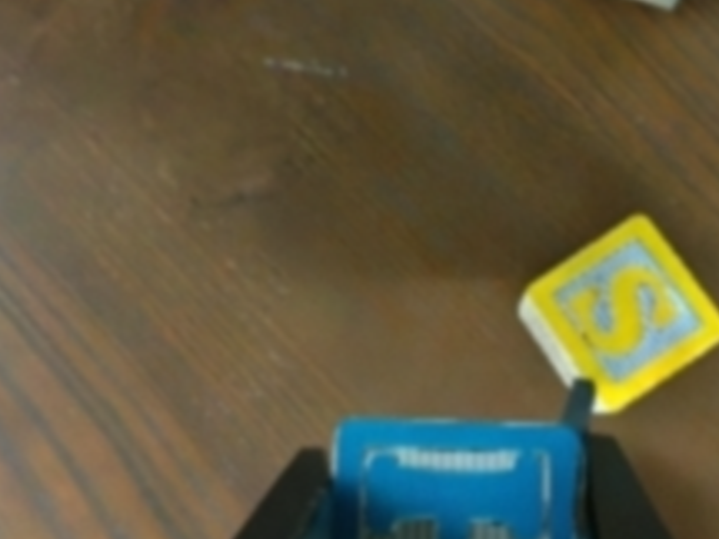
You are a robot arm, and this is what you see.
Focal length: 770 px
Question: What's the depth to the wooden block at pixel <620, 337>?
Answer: About 15.2 cm

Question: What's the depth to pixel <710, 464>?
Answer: About 17.4 cm

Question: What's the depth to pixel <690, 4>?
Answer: About 19.3 cm

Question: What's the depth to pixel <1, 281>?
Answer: About 20.7 cm

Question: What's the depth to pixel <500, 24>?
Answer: About 20.0 cm

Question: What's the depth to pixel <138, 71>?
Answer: About 21.2 cm

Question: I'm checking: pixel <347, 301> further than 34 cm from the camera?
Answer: No

